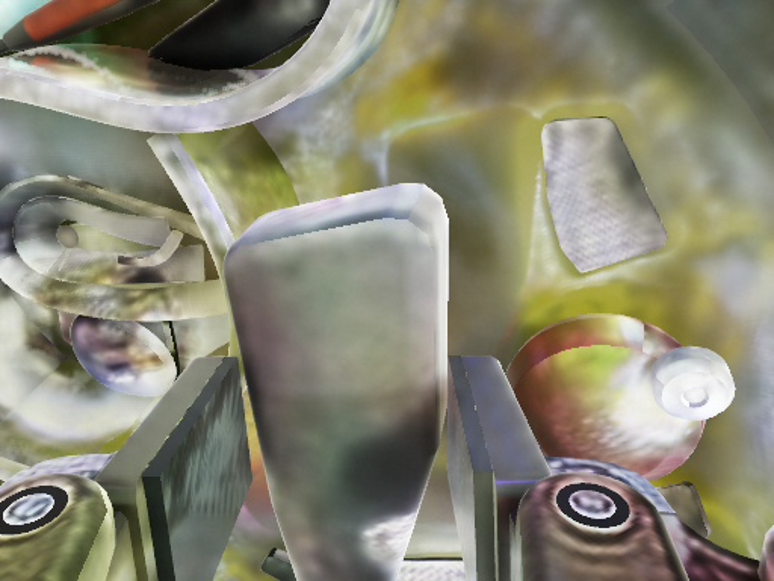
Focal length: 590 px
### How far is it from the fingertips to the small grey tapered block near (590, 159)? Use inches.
3.0

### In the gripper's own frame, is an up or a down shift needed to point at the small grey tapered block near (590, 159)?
up

